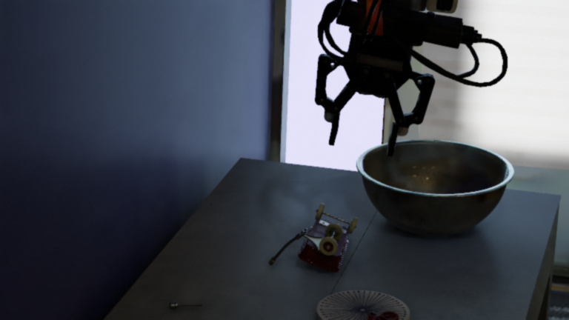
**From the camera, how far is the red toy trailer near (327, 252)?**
About 187 centimetres

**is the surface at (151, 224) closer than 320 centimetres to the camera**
Yes

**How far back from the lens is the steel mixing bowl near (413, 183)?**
About 210 centimetres

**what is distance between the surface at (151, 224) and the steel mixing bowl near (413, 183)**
About 36 centimetres

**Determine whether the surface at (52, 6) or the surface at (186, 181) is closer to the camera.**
The surface at (52, 6)

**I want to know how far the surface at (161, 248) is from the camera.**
About 201 centimetres

